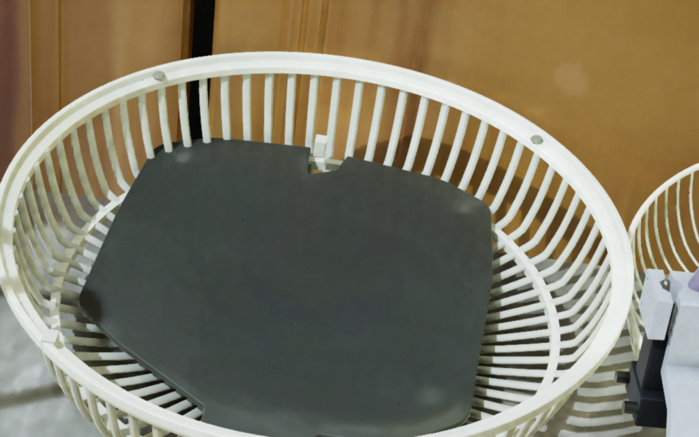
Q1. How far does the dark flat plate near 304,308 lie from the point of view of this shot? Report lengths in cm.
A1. From the lens, the dark flat plate near 304,308 is about 63.7 cm away.

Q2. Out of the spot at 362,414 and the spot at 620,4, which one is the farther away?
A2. In terms of distance to the camera, between the spot at 362,414 and the spot at 620,4 the larger belongs to the spot at 620,4.

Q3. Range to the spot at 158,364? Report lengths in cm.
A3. From the lens, the spot at 158,364 is about 60.1 cm away.

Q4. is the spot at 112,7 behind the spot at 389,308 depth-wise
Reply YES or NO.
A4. YES

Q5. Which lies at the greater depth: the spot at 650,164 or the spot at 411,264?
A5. Out of the spot at 650,164 and the spot at 411,264, the one further from the camera is the spot at 650,164.

